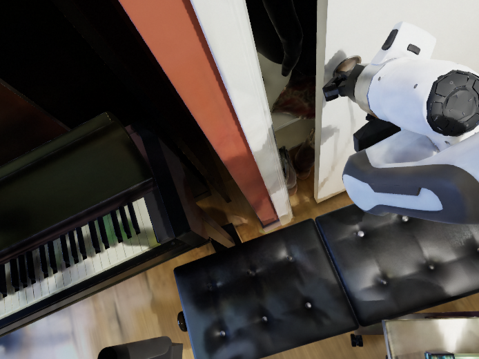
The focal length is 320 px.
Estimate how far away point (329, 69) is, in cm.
64.0
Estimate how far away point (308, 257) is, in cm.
98.9
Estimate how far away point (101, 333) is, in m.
1.590
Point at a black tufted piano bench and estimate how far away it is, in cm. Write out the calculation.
Position in the image: (350, 246)
Opposite edges: (334, 210), (369, 325)
Size in pixels = sqrt((369 - 334)**2 + (325 - 210)**2) = 120 px
True size ~ 34.8 cm
Distance = focal length * true size / size in pixels = 320 * 34.8 / 120 = 92.8 cm
